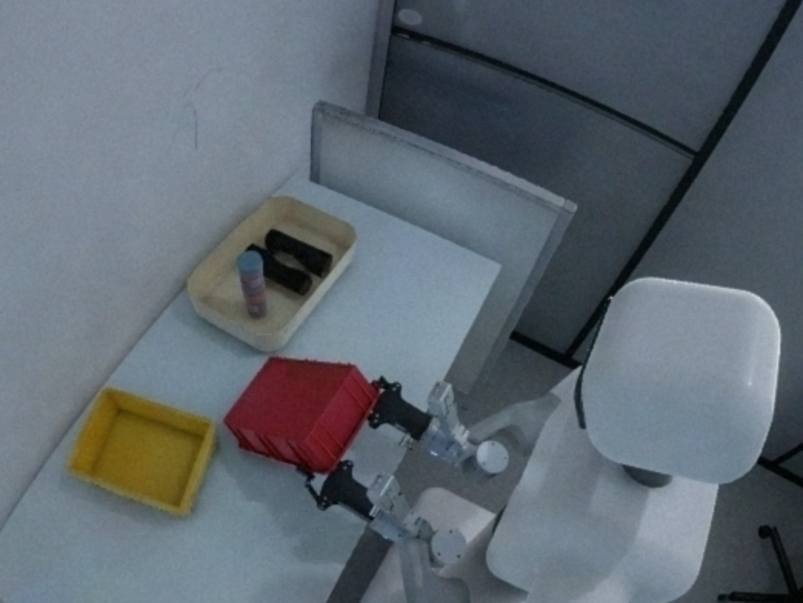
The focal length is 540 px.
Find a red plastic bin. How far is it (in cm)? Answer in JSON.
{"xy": [316, 394], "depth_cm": 84.3}
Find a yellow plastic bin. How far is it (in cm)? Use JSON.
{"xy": [142, 433], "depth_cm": 91.4}
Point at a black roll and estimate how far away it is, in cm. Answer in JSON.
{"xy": [296, 279], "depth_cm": 110.7}
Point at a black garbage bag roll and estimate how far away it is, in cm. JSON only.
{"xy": [277, 240], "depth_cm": 116.1}
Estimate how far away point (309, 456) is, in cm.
79.8
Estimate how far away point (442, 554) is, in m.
0.788
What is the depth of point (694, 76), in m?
1.061
